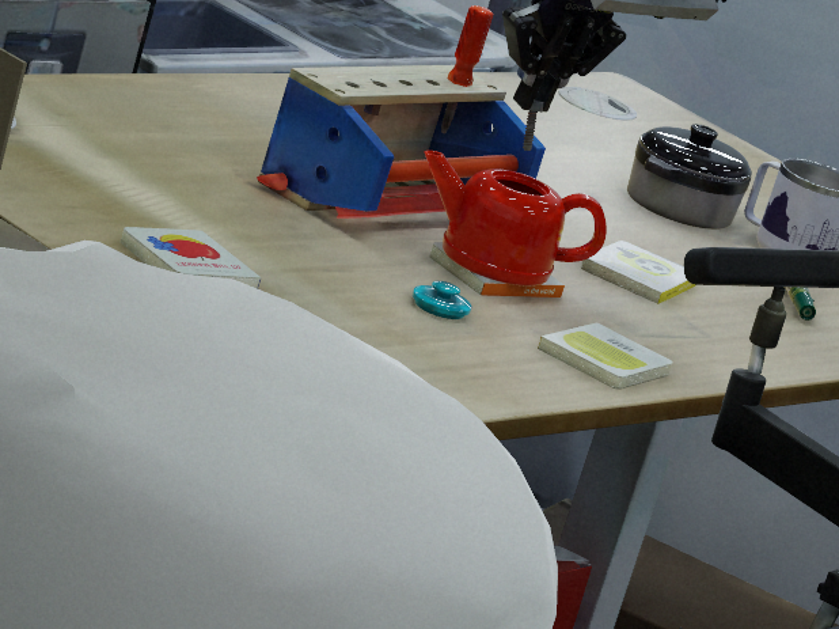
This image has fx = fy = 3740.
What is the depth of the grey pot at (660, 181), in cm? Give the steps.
True size ≈ 11.9 cm
Edges: (631, 172), (738, 208)
Size in the image = sqrt((738 - 631)^2 + (208 - 172)^2) = 113 px
Distance from the camera = focal length * true size / size in the image = 3740 * 11.9 / 113 = 393.9 cm
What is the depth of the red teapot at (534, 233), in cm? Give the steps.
True size ≈ 15.3 cm
Edges: (445, 210), (599, 250)
Size in the image = sqrt((599 - 445)^2 + (250 - 210)^2) = 159 px
Distance from the camera = focal length * true size / size in the image = 3740 * 15.3 / 159 = 359.9 cm
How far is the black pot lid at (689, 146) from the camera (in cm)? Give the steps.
True size ≈ 11.5 cm
Edges: (646, 132), (749, 166)
Size in the image = sqrt((749 - 646)^2 + (166 - 132)^2) = 108 px
Distance from the camera = focal length * true size / size in the image = 3740 * 11.5 / 108 = 398.2 cm
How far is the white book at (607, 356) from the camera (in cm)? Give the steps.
True size ≈ 9.8 cm
Edges: (558, 331), (653, 380)
Size in the image = sqrt((653 - 558)^2 + (380 - 331)^2) = 107 px
Distance from the camera = focal length * true size / size in the image = 3740 * 9.8 / 107 = 342.5 cm
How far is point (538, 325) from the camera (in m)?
3.48
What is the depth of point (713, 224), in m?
3.94
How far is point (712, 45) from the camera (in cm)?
487.6
